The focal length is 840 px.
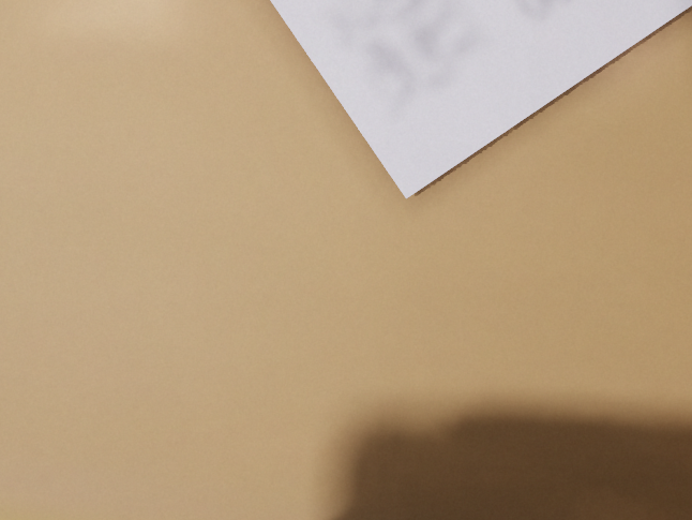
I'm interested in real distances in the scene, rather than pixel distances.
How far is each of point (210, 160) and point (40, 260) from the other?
25 millimetres

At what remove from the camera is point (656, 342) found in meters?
0.094

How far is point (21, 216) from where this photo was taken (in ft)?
0.333

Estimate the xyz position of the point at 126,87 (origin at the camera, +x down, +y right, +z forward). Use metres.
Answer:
(-0.020, -0.026, 0.097)

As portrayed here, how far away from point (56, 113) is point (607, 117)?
6.4cm

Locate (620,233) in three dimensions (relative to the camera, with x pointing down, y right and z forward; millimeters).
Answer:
(-3, 30, 93)

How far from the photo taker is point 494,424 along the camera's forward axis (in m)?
0.098

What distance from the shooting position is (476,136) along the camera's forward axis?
9.1 cm

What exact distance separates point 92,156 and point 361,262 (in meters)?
0.034

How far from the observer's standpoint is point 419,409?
0.323ft

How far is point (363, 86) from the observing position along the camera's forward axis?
92 millimetres

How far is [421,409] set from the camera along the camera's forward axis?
9.8 cm

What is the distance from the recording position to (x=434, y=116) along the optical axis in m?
0.091

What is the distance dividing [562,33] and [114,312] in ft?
0.200

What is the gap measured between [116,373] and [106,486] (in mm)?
14

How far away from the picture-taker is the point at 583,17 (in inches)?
3.45

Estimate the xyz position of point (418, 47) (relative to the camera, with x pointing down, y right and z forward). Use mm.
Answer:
(-23, 8, 90)

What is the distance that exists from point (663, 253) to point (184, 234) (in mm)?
54
